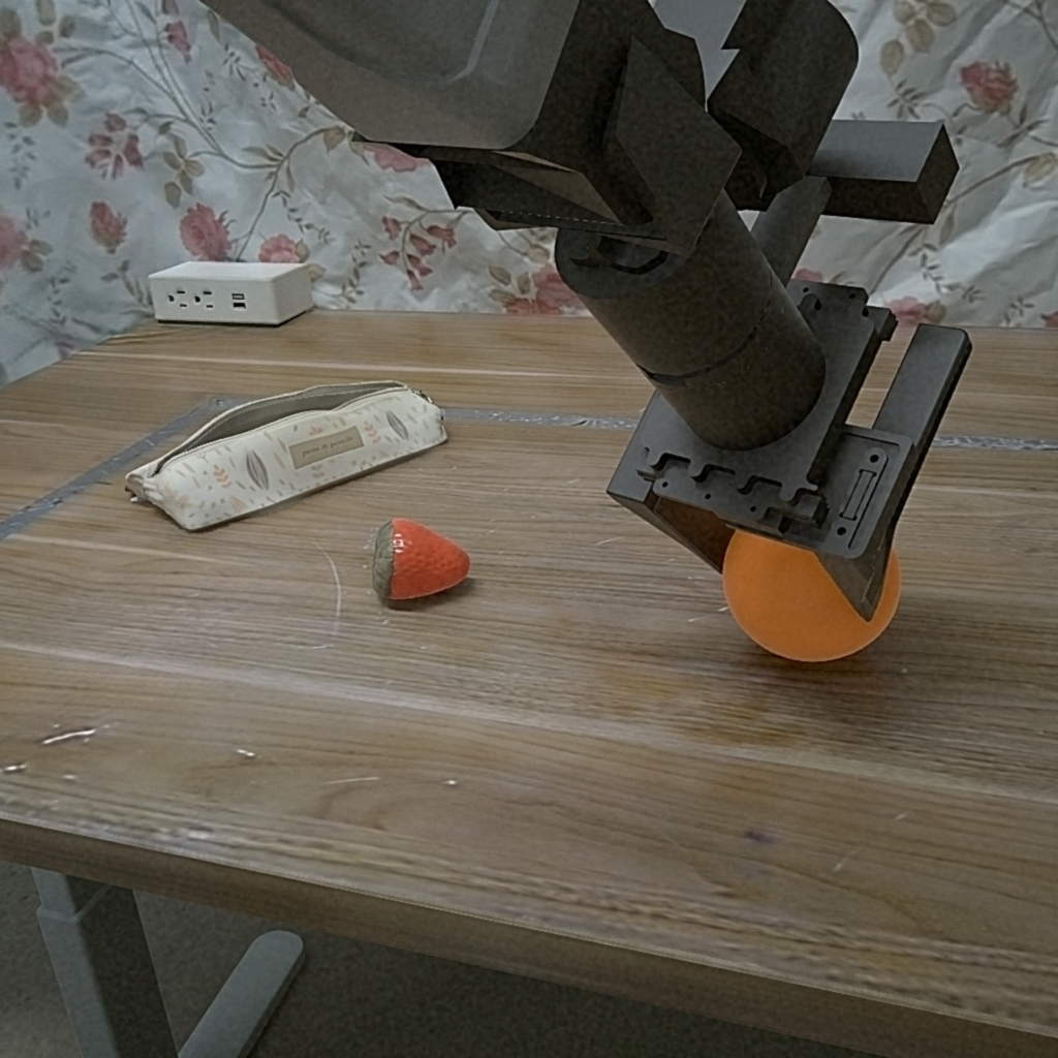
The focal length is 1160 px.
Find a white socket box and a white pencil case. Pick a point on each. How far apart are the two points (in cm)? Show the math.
White socket box: pixel (242, 288), depth ≈ 109.2 cm
White pencil case: pixel (220, 456), depth ≈ 70.0 cm
Difference in the image plane ≈ 20.1 cm
Depth difference = 109.2 − 70.0 = 39.2 cm
Straight-line distance = √(difference in the image plane² + depth difference²) = √(20.1² + 39.2²) = 44.1 cm
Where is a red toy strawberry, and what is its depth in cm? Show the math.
Location: (395, 565)
Edges: (373, 558), (468, 558)
Size in the image = 468 − 373 = 95 px
True size ≈ 4.9 cm
Depth = focal length × true size / size in the image = 1160 × 4.9 / 95 = 59.8 cm
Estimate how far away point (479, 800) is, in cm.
44.8
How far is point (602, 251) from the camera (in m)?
0.353
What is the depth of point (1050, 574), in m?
0.580
